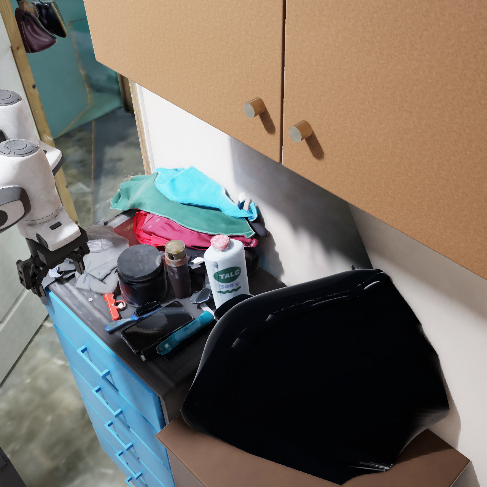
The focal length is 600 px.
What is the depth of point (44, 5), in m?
2.46
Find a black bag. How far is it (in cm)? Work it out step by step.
Pixel: (326, 362)
Opposite edges: (214, 326), (449, 408)
Span in pixels = sqrt((449 - 214)^2 + (408 - 326)^2) = 249 px
Physical span: about 54.7 cm
Distance from the camera = focal length * physical span / span in pixels = 600 * 54.7 / 249 = 131.8 cm
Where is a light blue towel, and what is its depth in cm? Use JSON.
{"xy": [166, 182], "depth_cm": 170.7}
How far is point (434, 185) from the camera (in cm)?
72.1
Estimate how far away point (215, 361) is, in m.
1.32
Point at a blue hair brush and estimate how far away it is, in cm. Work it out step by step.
Pixel: (113, 326)
Opposite edges: (106, 331), (159, 302)
Span in pixels = sqrt((159 - 106)^2 + (331 - 302)^2) = 60 px
Physical span: about 15.1 cm
Distance from the camera = focal length * physical span / span in pixels = 600 * 15.1 / 60 = 151.0 cm
